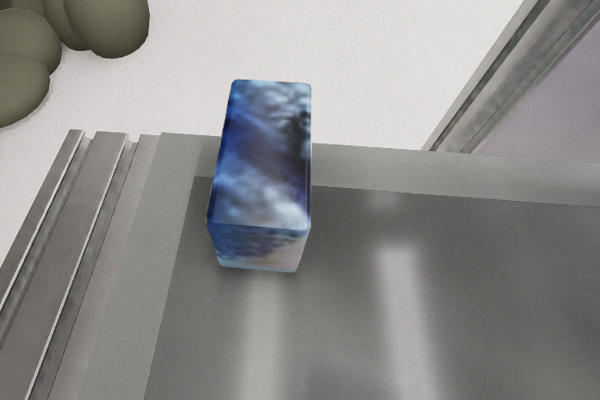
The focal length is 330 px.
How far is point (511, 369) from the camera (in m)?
0.14
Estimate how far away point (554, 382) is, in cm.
13.9
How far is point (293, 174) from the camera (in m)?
0.13
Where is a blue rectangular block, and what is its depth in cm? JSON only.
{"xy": [247, 182], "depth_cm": 12.8}
